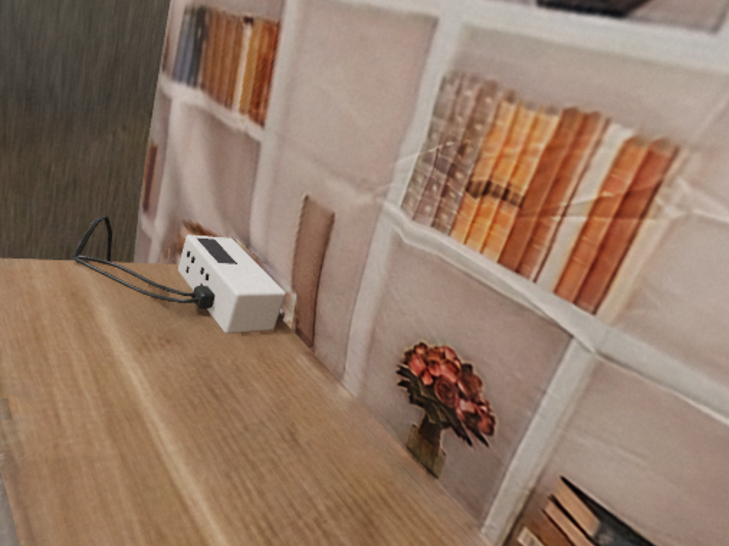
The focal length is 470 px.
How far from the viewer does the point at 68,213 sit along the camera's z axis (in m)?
1.659

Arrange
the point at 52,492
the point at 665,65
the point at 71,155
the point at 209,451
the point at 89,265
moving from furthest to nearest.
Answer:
1. the point at 71,155
2. the point at 89,265
3. the point at 209,451
4. the point at 52,492
5. the point at 665,65

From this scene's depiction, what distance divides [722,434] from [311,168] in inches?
15.28

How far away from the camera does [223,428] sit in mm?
365

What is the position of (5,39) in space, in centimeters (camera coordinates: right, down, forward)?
(-95.6, -62.3, 136.8)

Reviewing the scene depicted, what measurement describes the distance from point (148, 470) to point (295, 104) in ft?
1.164

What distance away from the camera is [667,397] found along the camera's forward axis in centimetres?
24.5

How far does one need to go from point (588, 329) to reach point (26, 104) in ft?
5.569

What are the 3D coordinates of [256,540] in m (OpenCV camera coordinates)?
(-0.065, 0.163, 0.287)

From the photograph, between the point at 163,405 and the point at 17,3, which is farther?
the point at 17,3

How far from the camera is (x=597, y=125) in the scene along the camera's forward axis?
273 millimetres

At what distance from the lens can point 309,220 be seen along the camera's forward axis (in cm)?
47.9

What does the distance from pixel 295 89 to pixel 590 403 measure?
39.6 centimetres

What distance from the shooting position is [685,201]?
24.1 centimetres

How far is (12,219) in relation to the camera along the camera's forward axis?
61.81 inches

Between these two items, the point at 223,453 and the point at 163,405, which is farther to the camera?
the point at 163,405

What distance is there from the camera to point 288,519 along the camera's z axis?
0.308 m

